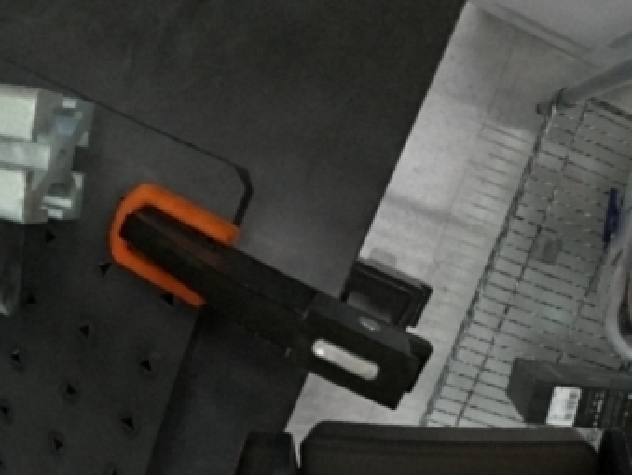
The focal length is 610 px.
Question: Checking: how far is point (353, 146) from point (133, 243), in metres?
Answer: 0.080 m.

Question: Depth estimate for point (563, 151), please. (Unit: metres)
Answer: 0.922 m.

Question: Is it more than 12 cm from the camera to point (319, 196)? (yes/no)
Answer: Yes.

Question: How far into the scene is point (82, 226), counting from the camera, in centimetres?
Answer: 20.4 cm.

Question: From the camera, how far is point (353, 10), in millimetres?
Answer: 201 mm.

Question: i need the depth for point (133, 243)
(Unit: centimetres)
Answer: 18.5 cm.

